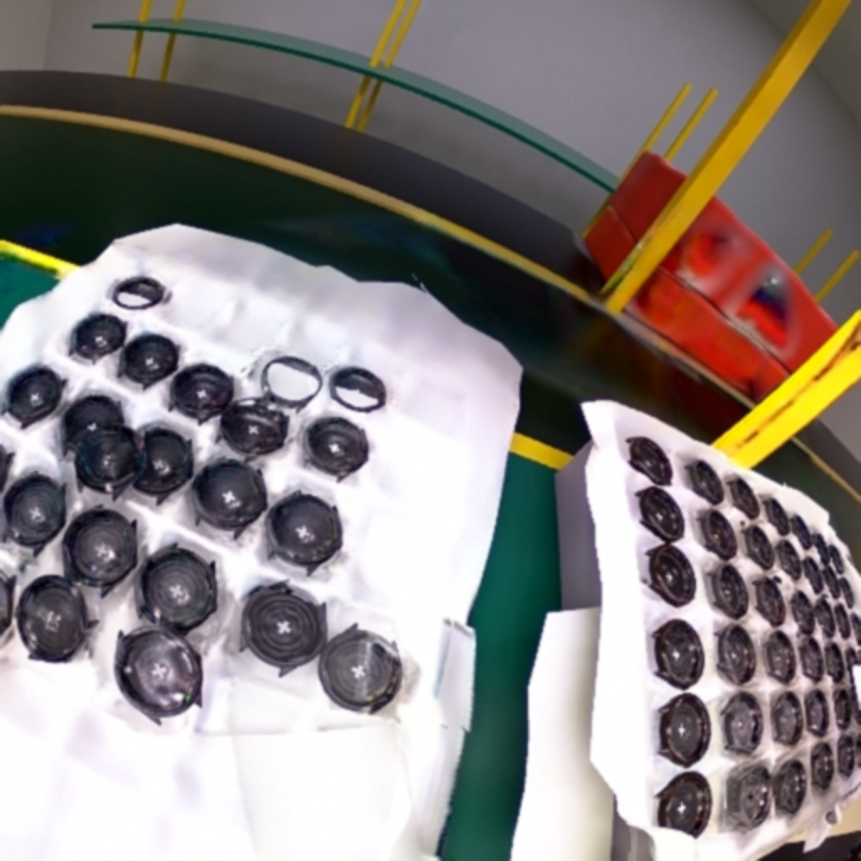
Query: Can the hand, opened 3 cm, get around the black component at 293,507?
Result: no
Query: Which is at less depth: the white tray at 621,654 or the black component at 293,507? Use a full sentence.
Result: Checking the white tray at 621,654 against the black component at 293,507, the one with less depth is the white tray.
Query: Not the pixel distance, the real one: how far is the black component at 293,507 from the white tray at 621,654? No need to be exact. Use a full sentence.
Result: The black component at 293,507 and the white tray at 621,654 are 21 cm apart.
